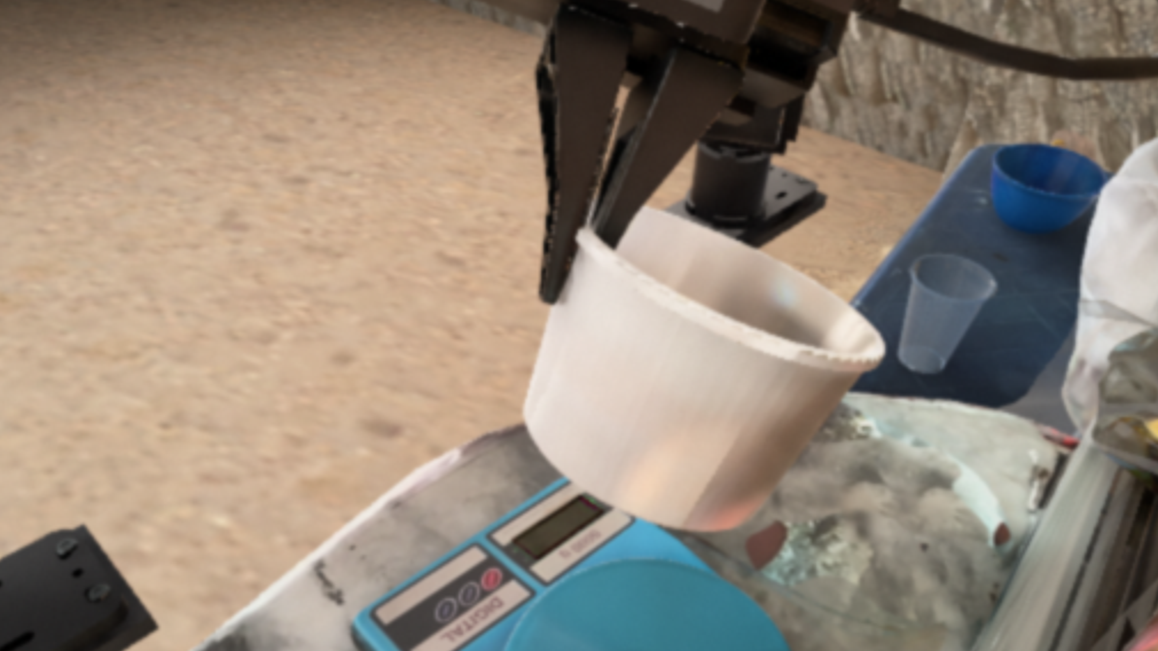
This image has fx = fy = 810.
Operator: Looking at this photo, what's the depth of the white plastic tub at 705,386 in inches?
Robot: 8.7
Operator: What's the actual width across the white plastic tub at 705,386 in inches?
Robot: 3.5
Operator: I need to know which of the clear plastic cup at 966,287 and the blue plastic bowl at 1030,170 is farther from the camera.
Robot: blue plastic bowl
